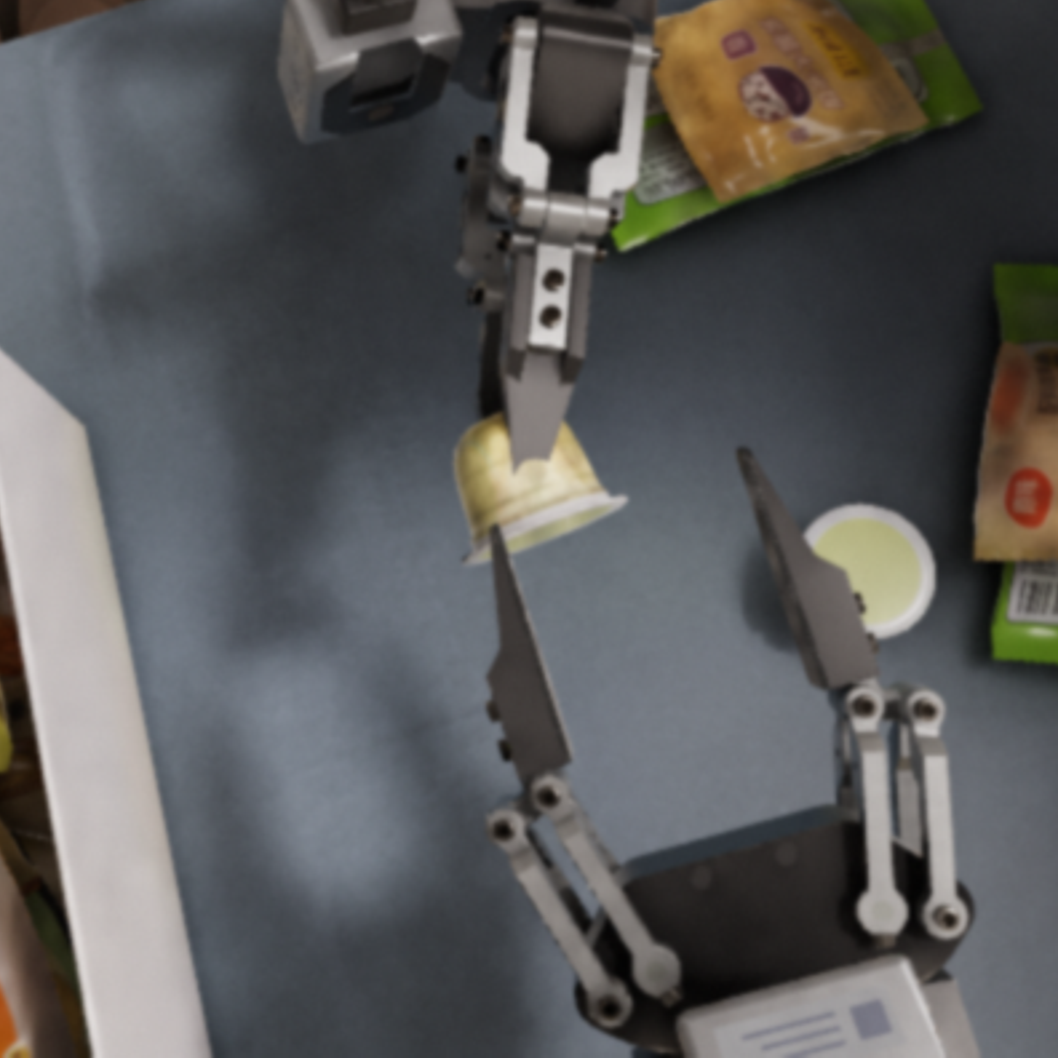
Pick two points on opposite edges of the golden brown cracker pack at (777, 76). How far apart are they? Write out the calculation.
Real span ≈ 8.9 cm
Endpoints: (670, 118), (873, 40)
Apparent span = √((873 - 670)² + (118 - 40)²) = 217 px
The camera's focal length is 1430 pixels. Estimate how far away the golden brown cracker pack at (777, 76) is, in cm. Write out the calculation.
Distance from the camera = focal length × real span / apparent span = 1430 × 8.9 / 217 = 58.6 cm
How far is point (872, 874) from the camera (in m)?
0.32
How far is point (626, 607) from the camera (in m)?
0.54
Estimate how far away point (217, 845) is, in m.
0.54
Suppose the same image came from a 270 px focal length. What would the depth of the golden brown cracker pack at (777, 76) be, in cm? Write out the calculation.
Distance from the camera = focal length × real span / apparent span = 270 × 8.9 / 217 = 11.1 cm
